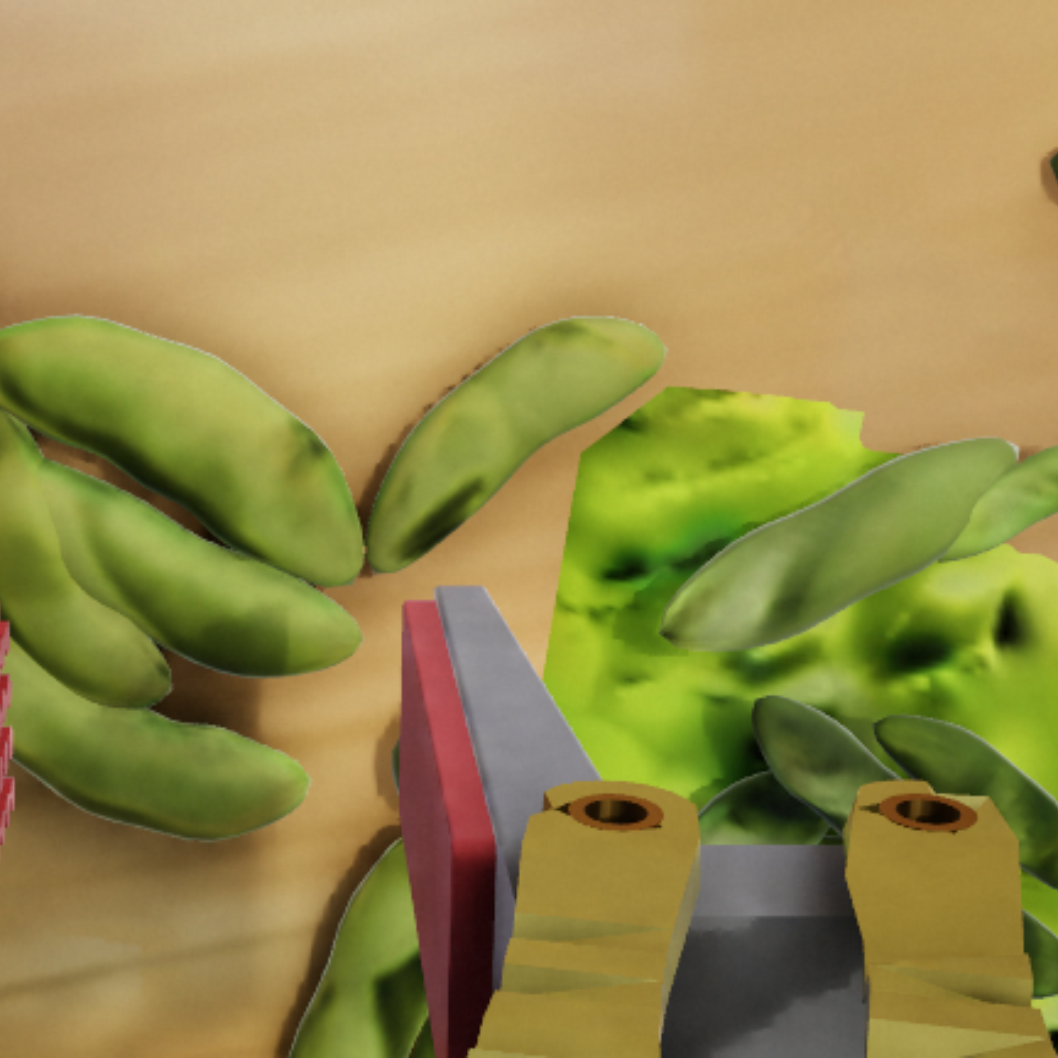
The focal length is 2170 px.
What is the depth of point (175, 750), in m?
0.25
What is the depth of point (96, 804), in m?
0.26
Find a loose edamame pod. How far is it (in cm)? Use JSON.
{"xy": [540, 400], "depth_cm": 24.1}
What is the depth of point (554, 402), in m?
0.24
